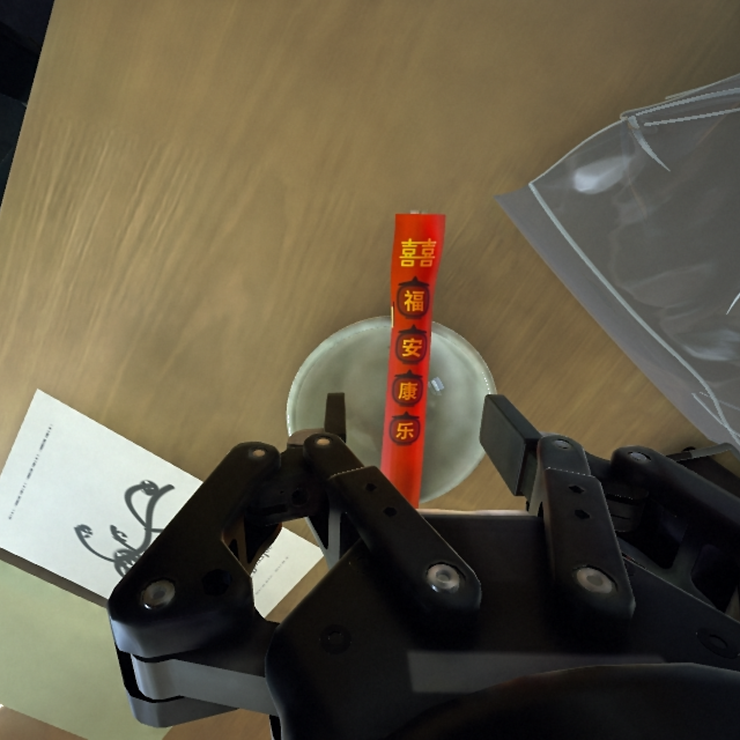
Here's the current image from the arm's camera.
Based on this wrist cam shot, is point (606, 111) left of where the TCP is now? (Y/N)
N
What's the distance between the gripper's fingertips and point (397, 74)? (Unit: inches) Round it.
8 in.
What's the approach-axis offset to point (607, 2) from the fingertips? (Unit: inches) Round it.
I'd say 6 in.
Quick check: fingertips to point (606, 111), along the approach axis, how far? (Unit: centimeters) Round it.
14 cm from the fingertips.
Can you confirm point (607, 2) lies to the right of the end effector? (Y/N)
Y
